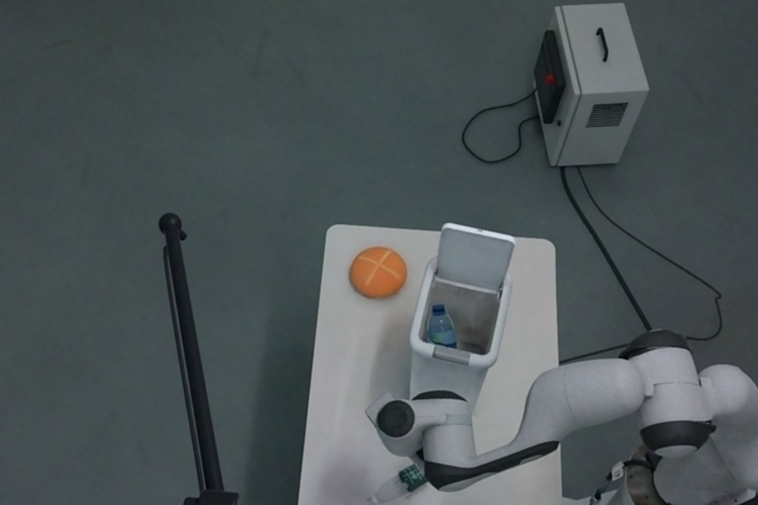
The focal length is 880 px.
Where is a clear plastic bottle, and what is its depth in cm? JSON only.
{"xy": [414, 476], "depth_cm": 199.9}
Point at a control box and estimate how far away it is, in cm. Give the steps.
Location: (608, 102)
Edge pixels: (551, 17), (558, 165)
Apparent span = √((558 − 551)² + (165 − 17)²) = 148 px
Real span ≈ 55.4 cm
Depth = focal length × real span / apparent span = 880 × 55.4 / 148 = 329.4 cm
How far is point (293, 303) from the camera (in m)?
3.161
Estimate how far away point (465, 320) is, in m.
2.137
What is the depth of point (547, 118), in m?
3.289
